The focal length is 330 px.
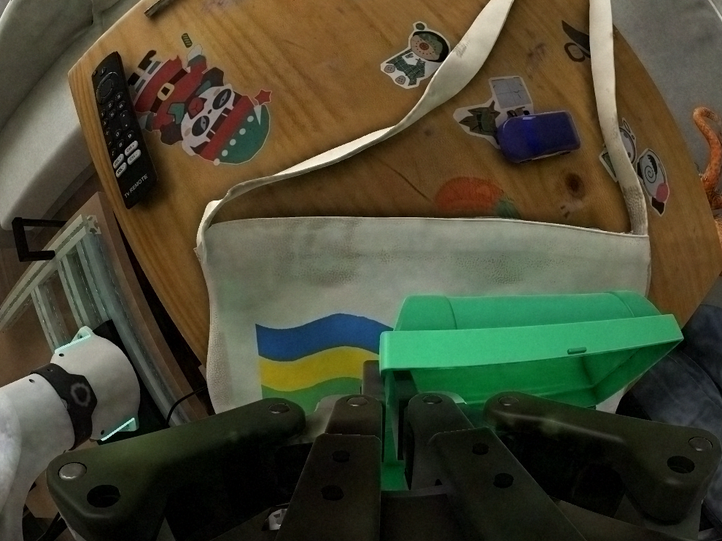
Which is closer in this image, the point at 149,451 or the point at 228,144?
the point at 149,451

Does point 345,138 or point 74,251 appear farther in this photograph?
point 74,251

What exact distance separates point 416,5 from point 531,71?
106mm

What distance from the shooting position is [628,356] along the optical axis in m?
0.123

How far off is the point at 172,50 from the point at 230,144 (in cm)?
12.0

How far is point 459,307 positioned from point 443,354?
2.5 centimetres

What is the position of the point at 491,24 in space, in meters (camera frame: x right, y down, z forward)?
(0.101, -0.192, 0.189)

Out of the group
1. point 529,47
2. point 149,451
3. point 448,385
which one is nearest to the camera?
point 149,451

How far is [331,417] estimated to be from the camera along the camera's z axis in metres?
0.067

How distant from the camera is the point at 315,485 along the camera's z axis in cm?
3.7

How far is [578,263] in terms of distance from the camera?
0.197 meters

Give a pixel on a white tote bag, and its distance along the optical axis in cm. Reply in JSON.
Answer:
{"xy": [289, 325], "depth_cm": 21.4}

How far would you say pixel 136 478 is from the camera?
0.036m

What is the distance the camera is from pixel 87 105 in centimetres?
20.5

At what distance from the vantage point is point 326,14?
0.654 feet

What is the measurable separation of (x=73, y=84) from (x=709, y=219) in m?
0.692

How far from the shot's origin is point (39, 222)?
0.368 m

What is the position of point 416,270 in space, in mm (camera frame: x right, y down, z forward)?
(35, 0, 204)

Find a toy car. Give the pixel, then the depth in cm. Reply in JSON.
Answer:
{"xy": [549, 130], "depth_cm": 18.2}
